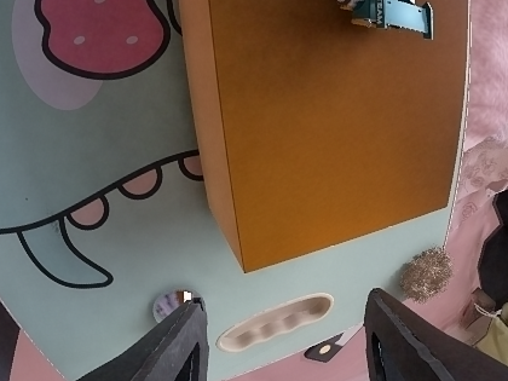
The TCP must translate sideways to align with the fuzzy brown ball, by 13.5 cm to the right.
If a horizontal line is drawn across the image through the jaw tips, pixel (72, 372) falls below it.
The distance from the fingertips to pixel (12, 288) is 18.4 cm.
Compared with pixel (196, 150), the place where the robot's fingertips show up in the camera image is lower.
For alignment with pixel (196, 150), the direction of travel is left.
